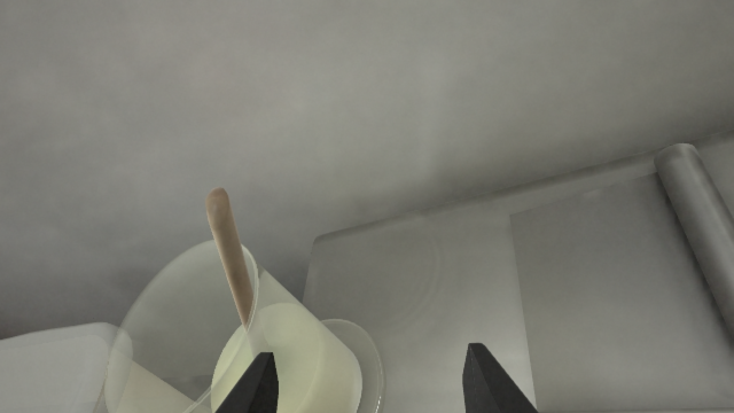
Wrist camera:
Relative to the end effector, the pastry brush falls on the left.
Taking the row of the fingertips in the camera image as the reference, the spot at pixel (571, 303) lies above it.
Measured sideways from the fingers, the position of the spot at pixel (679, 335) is 17.3 centimeters to the right.
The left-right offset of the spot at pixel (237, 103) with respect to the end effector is 10.6 centimeters to the left.
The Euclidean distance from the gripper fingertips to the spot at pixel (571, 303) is 22.8 centimeters.
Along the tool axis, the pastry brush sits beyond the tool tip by 8.8 centimeters.
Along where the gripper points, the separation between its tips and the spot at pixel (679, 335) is 10.0 centimeters.
